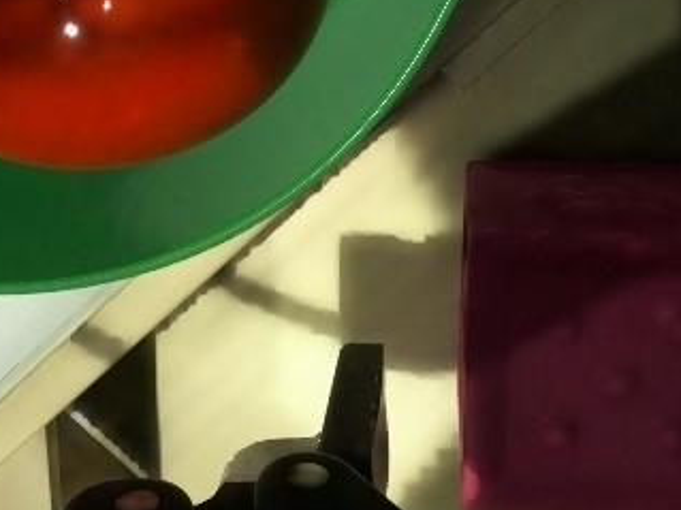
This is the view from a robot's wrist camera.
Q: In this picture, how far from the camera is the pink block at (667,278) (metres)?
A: 0.167
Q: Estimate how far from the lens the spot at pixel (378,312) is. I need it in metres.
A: 0.226
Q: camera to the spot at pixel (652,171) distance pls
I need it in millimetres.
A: 209
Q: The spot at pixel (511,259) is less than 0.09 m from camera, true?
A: No.
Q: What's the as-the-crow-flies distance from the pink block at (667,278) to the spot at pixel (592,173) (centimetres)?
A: 4.6
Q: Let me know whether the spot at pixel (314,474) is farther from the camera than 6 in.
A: No.
